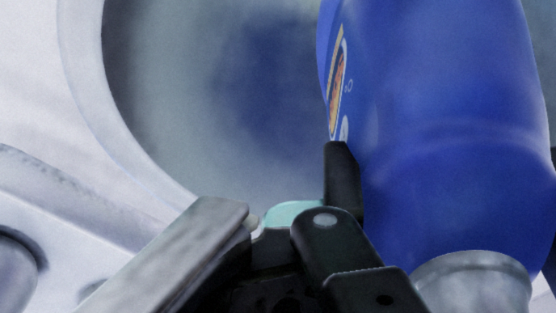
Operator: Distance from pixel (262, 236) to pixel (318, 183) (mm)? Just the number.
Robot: 128
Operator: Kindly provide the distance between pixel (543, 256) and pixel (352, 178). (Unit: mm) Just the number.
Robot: 41
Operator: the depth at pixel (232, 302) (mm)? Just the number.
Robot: 119
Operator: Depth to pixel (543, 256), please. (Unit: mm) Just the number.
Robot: 145
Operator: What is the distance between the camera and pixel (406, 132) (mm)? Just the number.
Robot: 144
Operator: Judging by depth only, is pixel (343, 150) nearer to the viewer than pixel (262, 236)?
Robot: no
